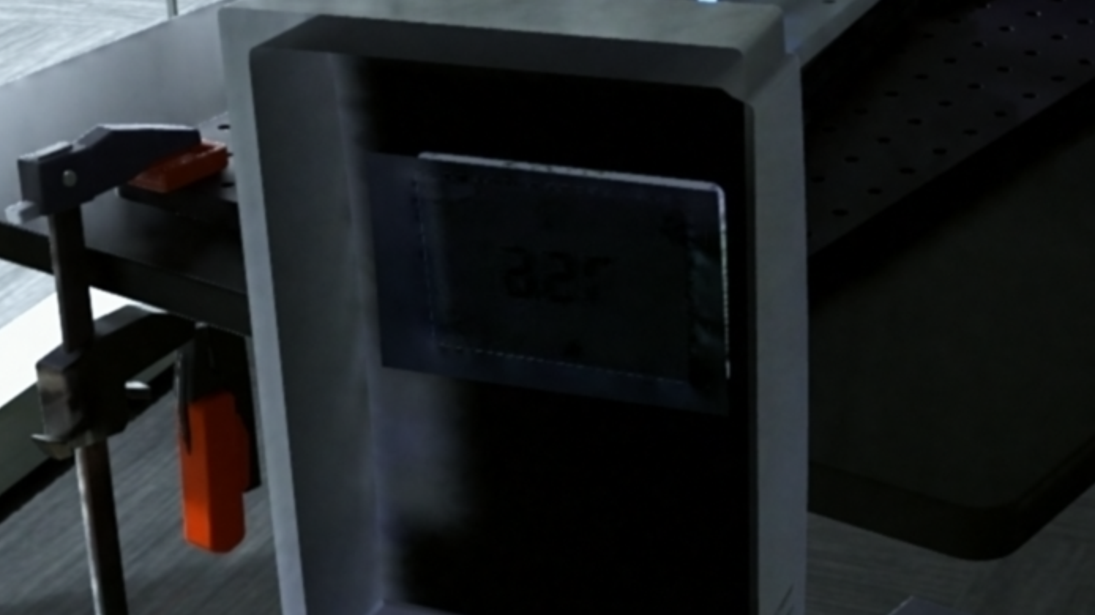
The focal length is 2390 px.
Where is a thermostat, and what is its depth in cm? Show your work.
Location: (594, 525)
Edge pixels: (257, 371), (807, 371)
Apparent size = 807 - 257 = 550 px
Real size ~ 8.8 cm
Distance = focal length * real size / apparent size = 2390 * 8.8 / 550 = 38.2 cm
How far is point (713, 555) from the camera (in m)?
0.38
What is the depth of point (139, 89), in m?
1.16
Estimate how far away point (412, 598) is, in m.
0.42
